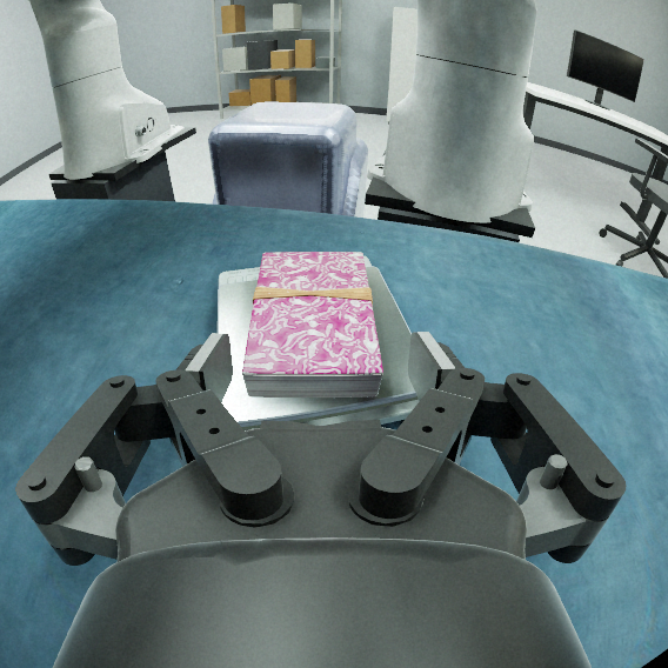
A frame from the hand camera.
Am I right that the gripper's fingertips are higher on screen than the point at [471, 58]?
No.
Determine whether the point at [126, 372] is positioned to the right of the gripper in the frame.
No.
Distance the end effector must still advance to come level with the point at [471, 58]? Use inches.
Approximately 5.1 in.
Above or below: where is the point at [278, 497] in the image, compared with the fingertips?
Below.
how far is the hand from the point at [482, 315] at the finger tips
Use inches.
Approximately 5.1 in.
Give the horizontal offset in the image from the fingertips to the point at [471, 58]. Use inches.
Right by 4.8 in.
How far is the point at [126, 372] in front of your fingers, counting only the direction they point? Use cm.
Approximately 2.5 cm.
